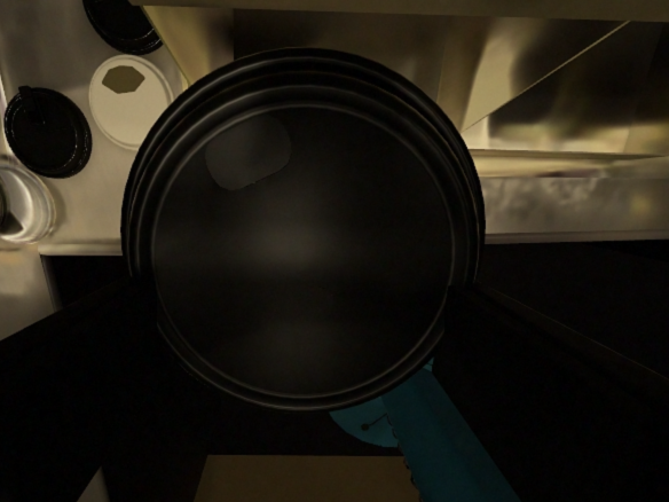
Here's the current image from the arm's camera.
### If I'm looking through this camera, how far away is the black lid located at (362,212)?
6.3 cm

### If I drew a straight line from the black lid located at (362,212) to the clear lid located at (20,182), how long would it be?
42.7 cm

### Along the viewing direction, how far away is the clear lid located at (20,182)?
34.4 cm

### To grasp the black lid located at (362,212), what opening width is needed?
7.7 cm

